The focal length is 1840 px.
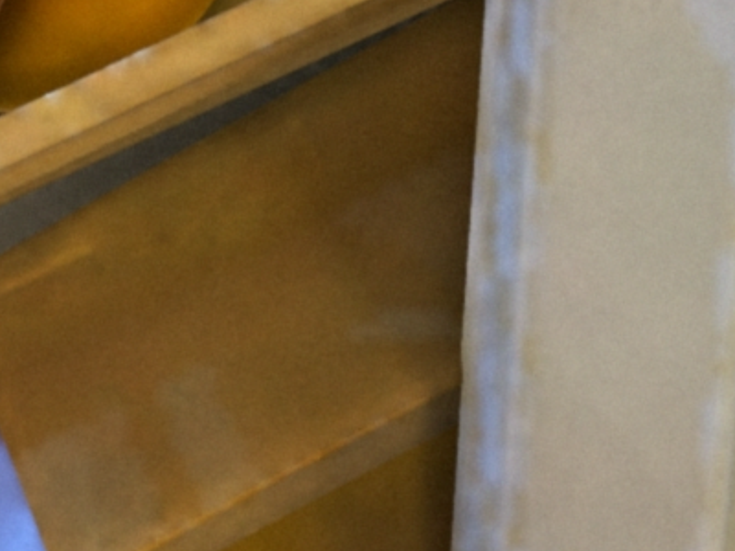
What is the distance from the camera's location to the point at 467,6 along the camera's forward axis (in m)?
0.204

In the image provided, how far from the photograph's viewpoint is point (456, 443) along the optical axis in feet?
0.606

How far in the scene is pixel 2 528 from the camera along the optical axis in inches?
7.49

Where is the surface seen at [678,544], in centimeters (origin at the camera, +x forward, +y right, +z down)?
(17.9, 3.0, 2.6)

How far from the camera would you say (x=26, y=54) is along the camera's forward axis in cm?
23.0

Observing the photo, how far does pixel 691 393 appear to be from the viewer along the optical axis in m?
0.175

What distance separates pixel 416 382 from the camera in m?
0.184

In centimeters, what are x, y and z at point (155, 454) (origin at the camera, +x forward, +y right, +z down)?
(18.9, -2.2, 1.9)

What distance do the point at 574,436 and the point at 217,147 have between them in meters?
0.055

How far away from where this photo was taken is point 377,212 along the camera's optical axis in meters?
0.195

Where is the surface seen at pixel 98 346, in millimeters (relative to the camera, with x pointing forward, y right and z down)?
(197, -29, 8)

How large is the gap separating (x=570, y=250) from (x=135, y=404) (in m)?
0.051

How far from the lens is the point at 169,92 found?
0.184 meters

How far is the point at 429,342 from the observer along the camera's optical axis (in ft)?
0.610
